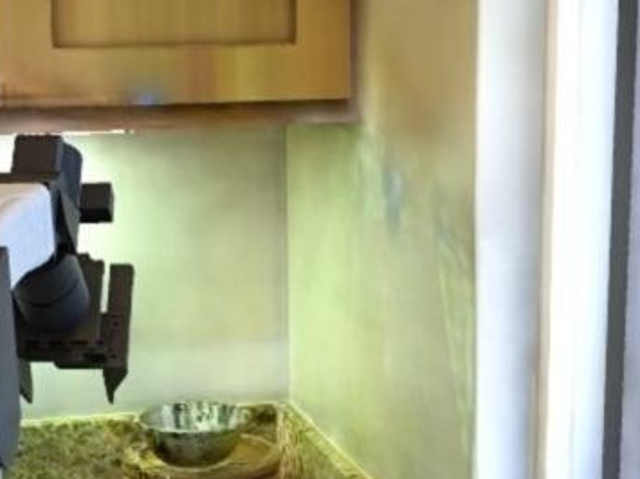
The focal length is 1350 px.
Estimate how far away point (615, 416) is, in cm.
184.7
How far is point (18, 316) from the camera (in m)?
1.125
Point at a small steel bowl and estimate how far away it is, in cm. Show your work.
Position in the image: (208, 438)
Edges: (144, 434), (241, 434)
Span in the image = 241 - 144 = 97 px
True span ≈ 11.2 cm
Distance = focal length × true span / span in the image = 1350 × 11.2 / 97 = 155.9 cm
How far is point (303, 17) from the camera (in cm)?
134.2
